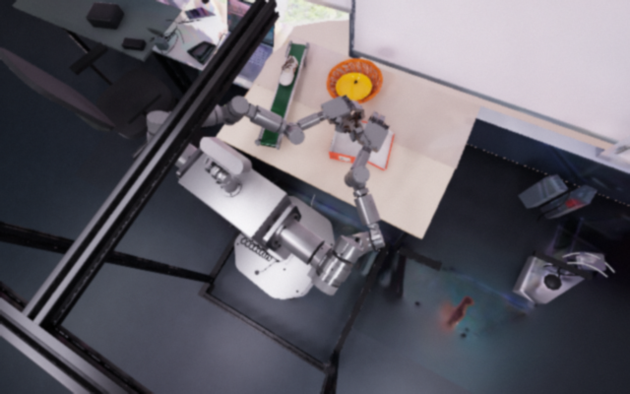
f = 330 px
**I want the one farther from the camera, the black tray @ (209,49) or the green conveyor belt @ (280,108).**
The black tray

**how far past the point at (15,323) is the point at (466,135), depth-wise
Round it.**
1.2 metres

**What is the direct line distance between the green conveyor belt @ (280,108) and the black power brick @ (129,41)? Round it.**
1.3 metres

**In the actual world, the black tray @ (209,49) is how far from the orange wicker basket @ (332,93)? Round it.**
1.0 metres

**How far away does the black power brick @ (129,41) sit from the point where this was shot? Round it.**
2.2 metres

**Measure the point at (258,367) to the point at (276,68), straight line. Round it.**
1.9 metres

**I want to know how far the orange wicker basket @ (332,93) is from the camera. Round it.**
1.8 metres

